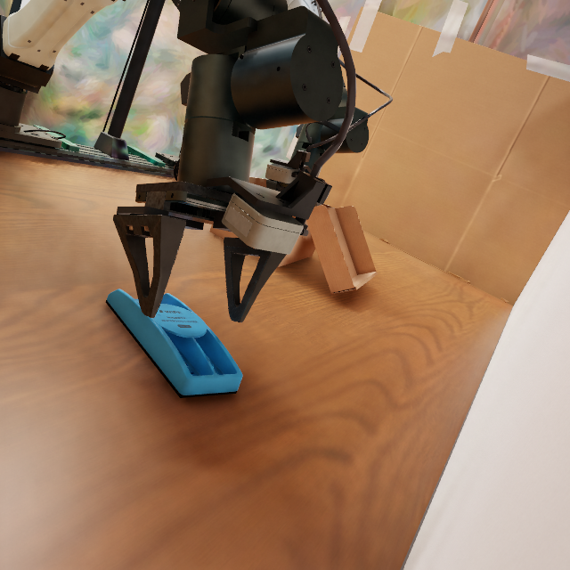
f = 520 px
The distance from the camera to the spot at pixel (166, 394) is 37.8 cm.
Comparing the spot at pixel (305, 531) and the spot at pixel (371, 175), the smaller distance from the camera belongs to the spot at pixel (305, 531).
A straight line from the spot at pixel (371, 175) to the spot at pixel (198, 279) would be 109.8 cm long.
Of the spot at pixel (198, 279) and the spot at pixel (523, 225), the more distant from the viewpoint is the spot at pixel (523, 225).
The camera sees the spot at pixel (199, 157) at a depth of 39.6 cm.
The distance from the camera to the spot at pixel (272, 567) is 27.3 cm.
